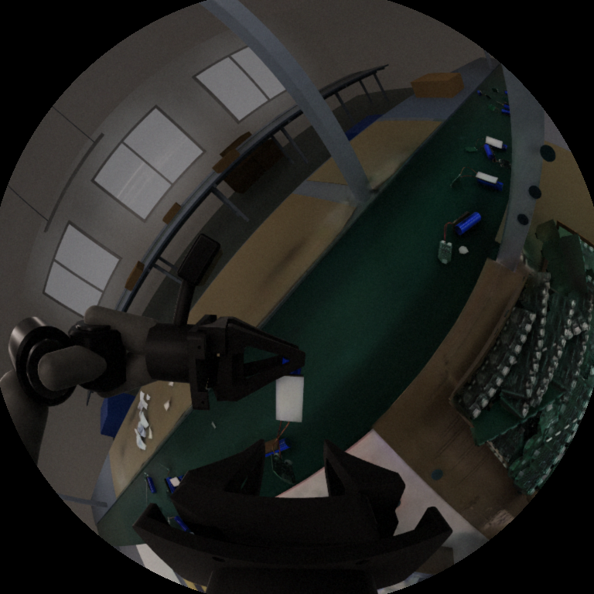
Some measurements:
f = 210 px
1. Measure the sideways offset of the green panel at (471, 404) from the jaws. Give it in cm. Tell me briefly.
18.8 centimetres to the right, roughly.
2. Approach-axis distance from fingertips to the white backing paper at (285, 411), please. Give it in cm. Tell me briefly.
Still 7.4 centimetres.
3. is pixel (494, 413) more right than the gripper fingers
(Y/N)
Y
4. In end-effector terms, how much left/right and up/down until the tool tip points at pixel (496, 268) in cm? Tell me briefly.
Shift 33.2 centimetres to the right and 15.4 centimetres up.
